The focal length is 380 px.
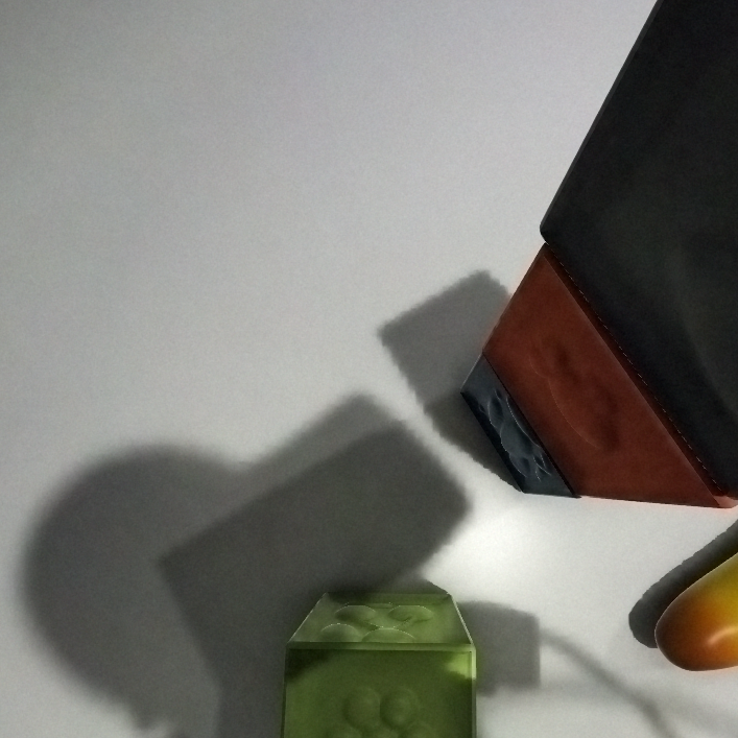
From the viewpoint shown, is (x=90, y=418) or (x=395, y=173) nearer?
(x=90, y=418)

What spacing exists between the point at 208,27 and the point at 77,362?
18.2 centimetres

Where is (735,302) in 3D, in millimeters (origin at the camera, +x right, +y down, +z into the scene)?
(41, -7, 40)

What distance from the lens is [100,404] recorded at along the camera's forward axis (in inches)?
7.22

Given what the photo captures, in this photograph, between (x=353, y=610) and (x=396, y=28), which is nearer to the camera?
(x=353, y=610)

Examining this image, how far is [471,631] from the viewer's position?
0.451ft

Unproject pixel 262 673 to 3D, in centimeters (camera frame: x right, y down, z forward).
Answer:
(-4.3, 12.4, 14.1)

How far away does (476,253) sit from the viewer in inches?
7.42

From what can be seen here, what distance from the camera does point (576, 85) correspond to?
21.1 centimetres

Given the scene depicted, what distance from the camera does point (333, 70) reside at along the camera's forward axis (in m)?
0.23

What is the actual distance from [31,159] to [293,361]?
0.537ft

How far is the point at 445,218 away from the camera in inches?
7.69

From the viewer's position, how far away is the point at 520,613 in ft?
0.45

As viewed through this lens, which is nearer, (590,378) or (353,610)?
(590,378)

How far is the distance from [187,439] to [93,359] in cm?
5.7

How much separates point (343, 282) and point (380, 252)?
0.074ft

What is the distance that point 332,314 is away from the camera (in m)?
0.19
